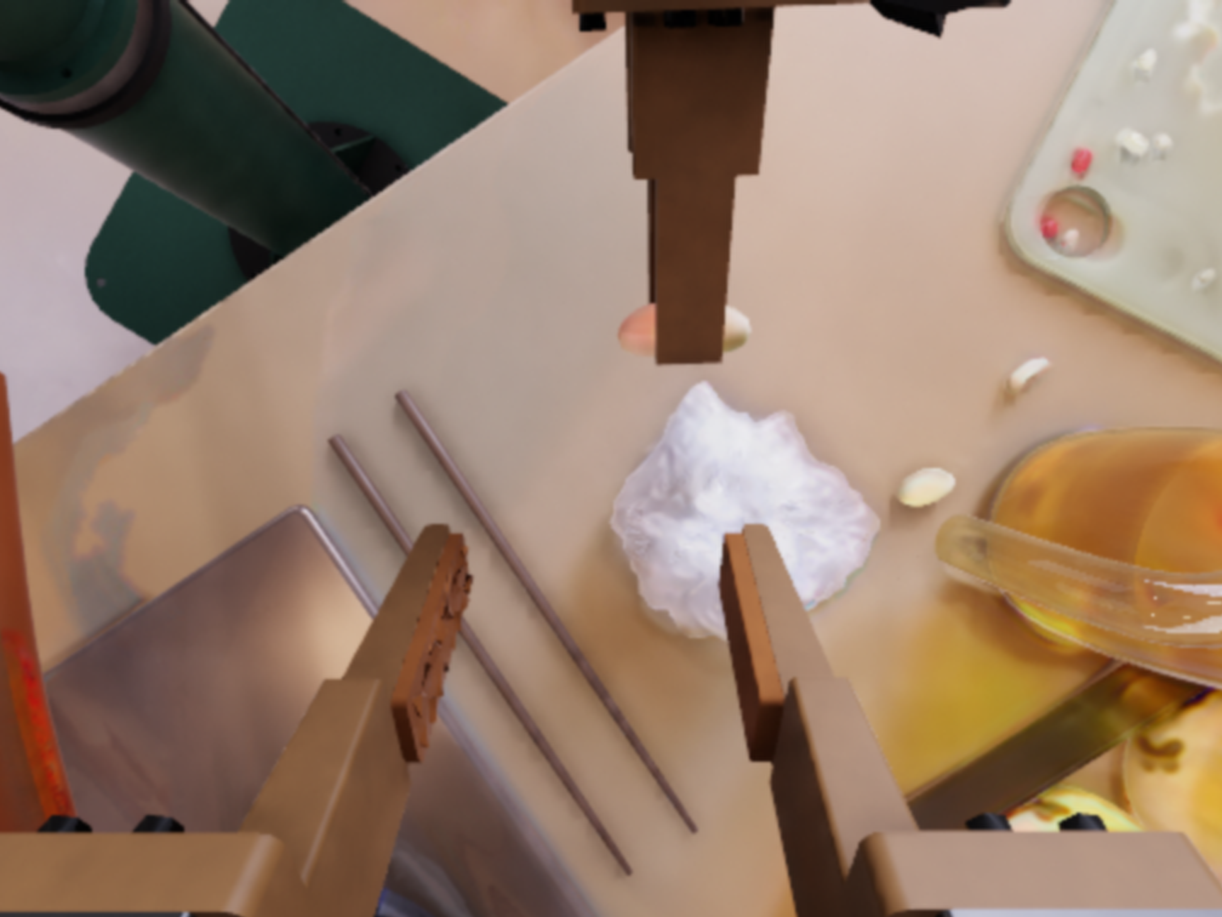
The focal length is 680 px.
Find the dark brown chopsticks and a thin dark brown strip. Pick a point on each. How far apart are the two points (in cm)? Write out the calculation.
Dark brown chopsticks: pixel (461, 488), depth ~ 30.3 cm
Thin dark brown strip: pixel (500, 682), depth ~ 30.8 cm
Offset across the image ~ 8.9 cm
Depth offset = 30.8 - 30.3 = 0.5 cm
Straight-line distance = sqrt(offset across the image**2 + depth offset**2) = sqrt(8.9**2 + 0.5**2) = 8.9 cm
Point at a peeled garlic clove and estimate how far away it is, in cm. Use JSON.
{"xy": [924, 488], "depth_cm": 29.7}
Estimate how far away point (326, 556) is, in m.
0.305
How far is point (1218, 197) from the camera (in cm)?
29.6
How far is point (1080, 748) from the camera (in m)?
0.259
